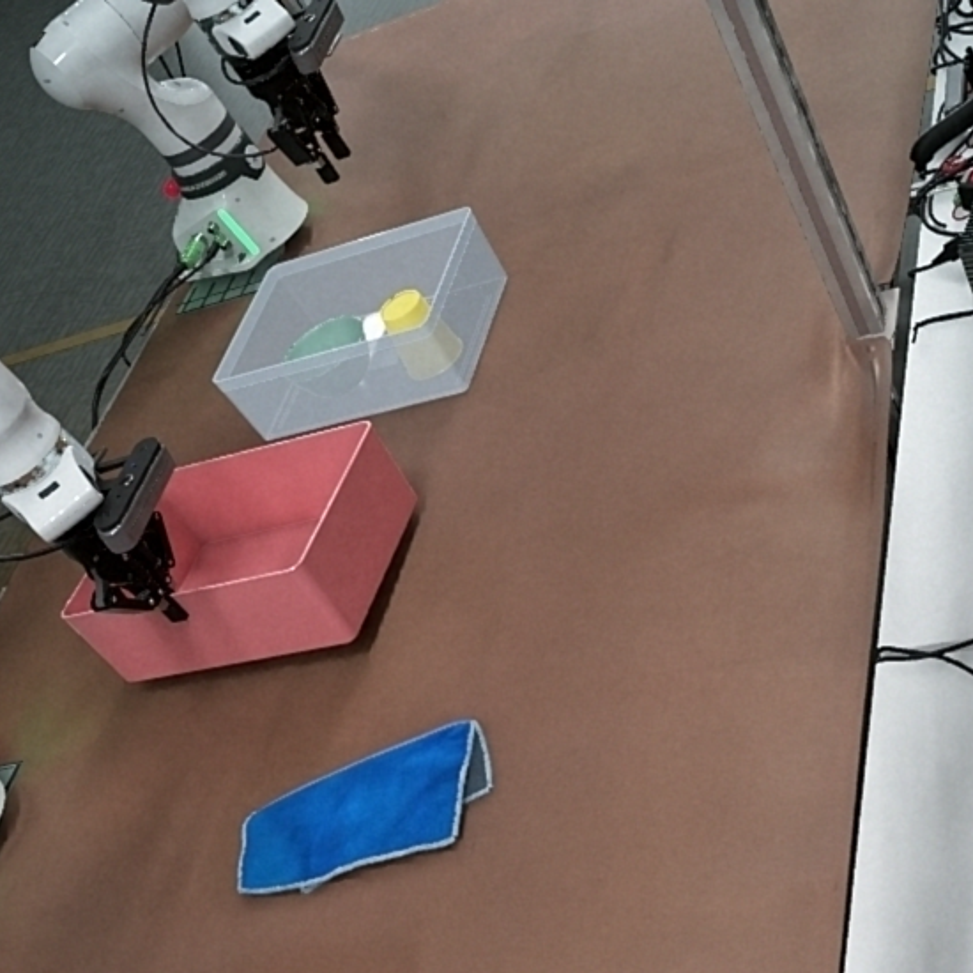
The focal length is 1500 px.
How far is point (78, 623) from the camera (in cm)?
157.4
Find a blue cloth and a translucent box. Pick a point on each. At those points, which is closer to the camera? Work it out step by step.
Blue cloth: pixel (287, 855), depth ≈ 139.1 cm
Translucent box: pixel (443, 338), depth ≈ 175.3 cm
Compare the depths: 139.1 < 175.3
Closer: blue cloth
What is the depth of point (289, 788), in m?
1.471
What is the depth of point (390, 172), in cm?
227.0
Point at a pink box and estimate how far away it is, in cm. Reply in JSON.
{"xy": [294, 588], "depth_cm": 147.2}
